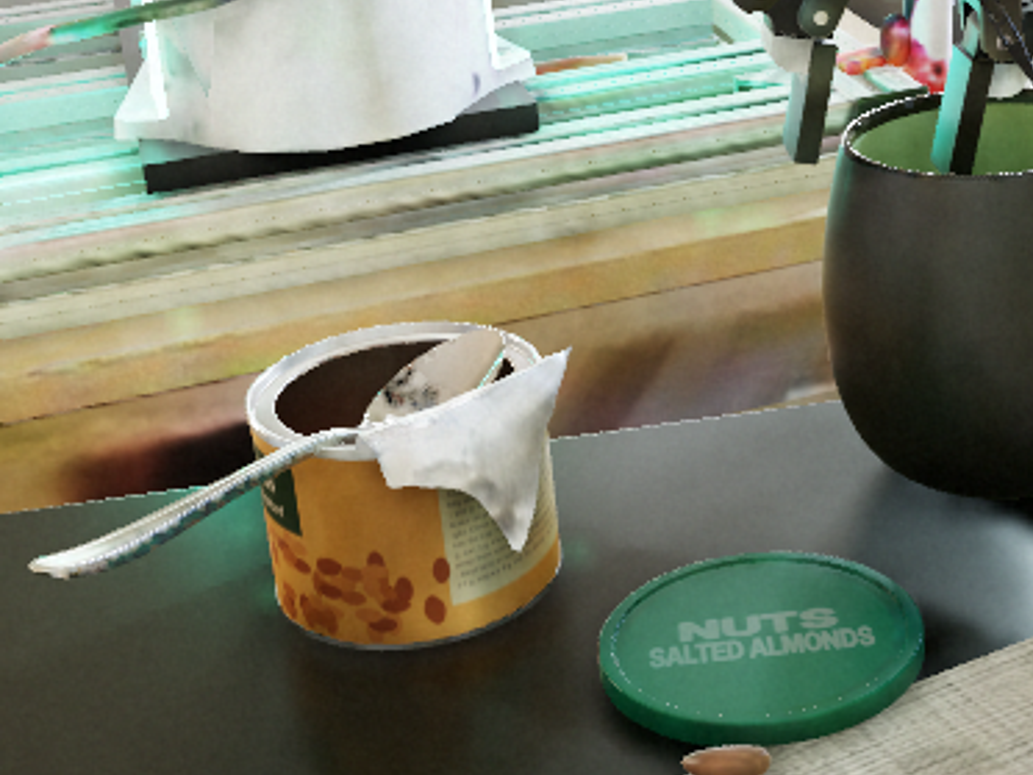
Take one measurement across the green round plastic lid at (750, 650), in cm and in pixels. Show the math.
True size ≈ 8.7 cm
Edge pixels: (597, 650), (924, 650)
Size in pixels = 924 − 597 = 327 px
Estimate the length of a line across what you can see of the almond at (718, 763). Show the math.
True size ≈ 2.2 cm
Edge pixels: (683, 763), (769, 763)
Size in pixels = 769 − 683 = 86 px
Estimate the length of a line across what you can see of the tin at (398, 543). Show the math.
True size ≈ 9.2 cm
Edge pixels: (284, 616), (549, 448)
Size in pixels = √((549 − 284)² + (616 − 448)²) = 314 px
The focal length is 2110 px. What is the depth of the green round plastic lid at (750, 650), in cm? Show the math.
Depth = focal length × true size ÷ size in pixels = 2110 × 8.7 ÷ 327 = 56.1 cm
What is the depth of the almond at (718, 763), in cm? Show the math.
Depth = focal length × true size ÷ size in pixels = 2110 × 2.2 ÷ 86 = 54.0 cm
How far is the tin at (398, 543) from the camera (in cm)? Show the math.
Depth = focal length × true size ÷ size in pixels = 2110 × 9.2 ÷ 314 = 61.8 cm
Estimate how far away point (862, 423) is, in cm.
63.5
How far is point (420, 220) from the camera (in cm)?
90.9
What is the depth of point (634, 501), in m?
0.658
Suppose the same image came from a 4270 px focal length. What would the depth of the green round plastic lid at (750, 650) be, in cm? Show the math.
Depth = focal length × true size ÷ size in pixels = 4270 × 8.7 ÷ 327 = 113.6 cm
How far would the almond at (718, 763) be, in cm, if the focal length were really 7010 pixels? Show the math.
Depth = focal length × true size ÷ size in pixels = 7010 × 2.2 ÷ 86 = 179.3 cm
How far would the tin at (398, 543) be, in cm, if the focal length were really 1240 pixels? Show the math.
Depth = focal length × true size ÷ size in pixels = 1240 × 9.2 ÷ 314 = 36.3 cm
